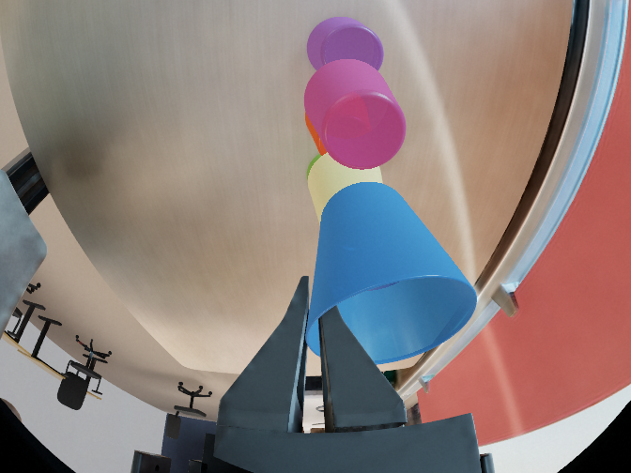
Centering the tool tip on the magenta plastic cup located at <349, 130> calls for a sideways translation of 0.9 in right.
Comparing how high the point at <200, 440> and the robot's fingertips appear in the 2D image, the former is lower.
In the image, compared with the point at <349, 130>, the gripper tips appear lower.
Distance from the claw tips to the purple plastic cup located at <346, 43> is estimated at 7.6 in.
